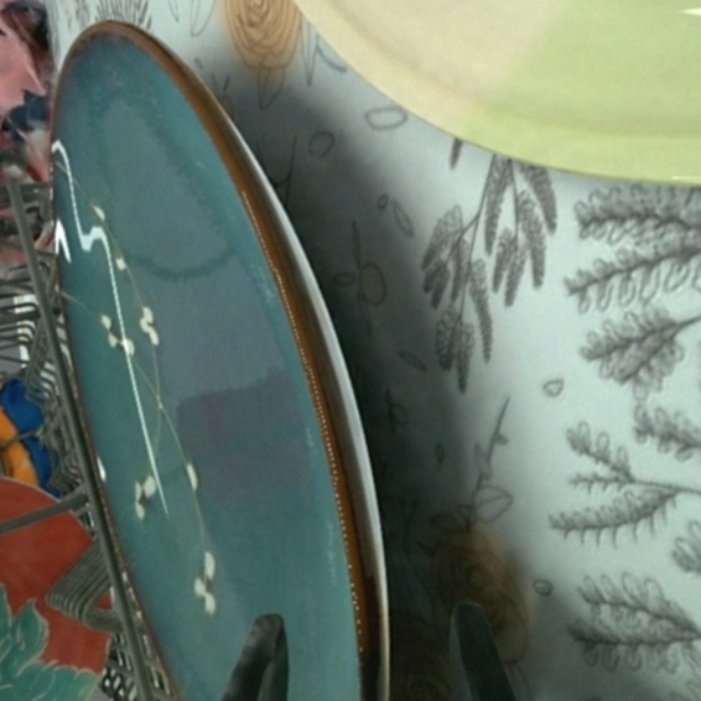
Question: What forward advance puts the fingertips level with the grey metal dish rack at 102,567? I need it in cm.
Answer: 20.5cm

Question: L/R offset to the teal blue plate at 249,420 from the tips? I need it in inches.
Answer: 1.3in left

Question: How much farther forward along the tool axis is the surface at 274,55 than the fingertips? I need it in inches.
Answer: 3.3in

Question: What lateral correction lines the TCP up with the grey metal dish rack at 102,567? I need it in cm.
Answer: 14.7cm left

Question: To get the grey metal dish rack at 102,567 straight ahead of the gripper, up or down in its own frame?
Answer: down

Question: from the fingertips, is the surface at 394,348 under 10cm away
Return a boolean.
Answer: true

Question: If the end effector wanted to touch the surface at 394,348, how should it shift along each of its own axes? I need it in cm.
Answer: 0.5cm right, 3.8cm up, 4.4cm forward

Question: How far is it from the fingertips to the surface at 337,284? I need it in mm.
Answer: 78mm

